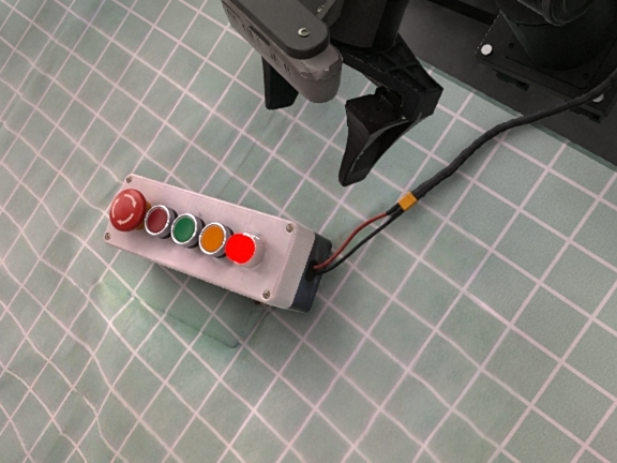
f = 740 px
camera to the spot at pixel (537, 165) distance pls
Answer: 553 millimeters.
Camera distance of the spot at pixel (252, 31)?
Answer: 382 millimeters.
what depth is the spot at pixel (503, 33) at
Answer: 617 millimeters.
